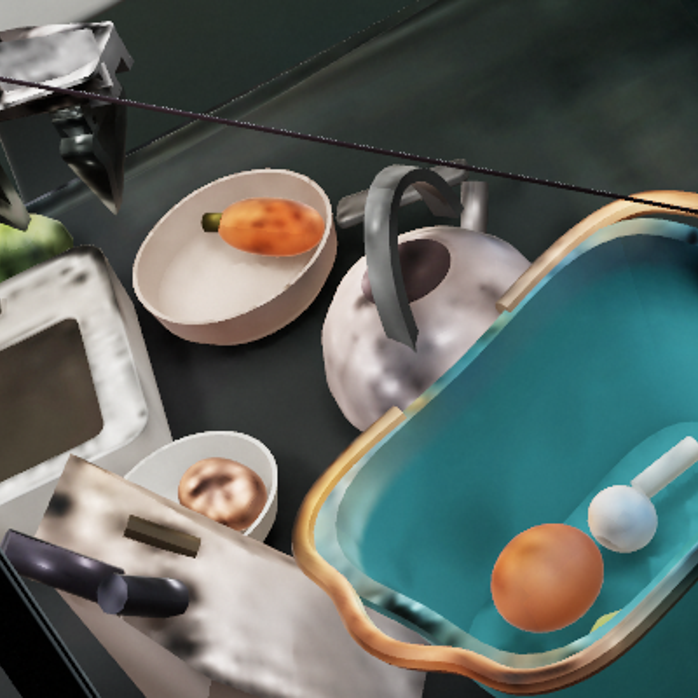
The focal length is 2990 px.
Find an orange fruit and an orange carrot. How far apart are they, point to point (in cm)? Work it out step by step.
Orange fruit: at (527, 573), depth ≈ 137.3 cm
Orange carrot: at (246, 227), depth ≈ 167.7 cm
Difference across the image ≈ 21.2 cm
Depth difference = 167.7 − 137.3 = 30.4 cm
Straight-line distance = √(difference across the image² + depth difference²) = √(21.2² + 30.4²) = 37.1 cm
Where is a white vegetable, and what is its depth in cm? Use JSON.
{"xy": [636, 515], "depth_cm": 139.5}
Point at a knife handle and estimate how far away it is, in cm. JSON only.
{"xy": [131, 594], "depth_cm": 135.2}
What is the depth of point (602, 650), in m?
1.234
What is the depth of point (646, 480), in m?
1.414
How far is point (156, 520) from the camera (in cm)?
141.5
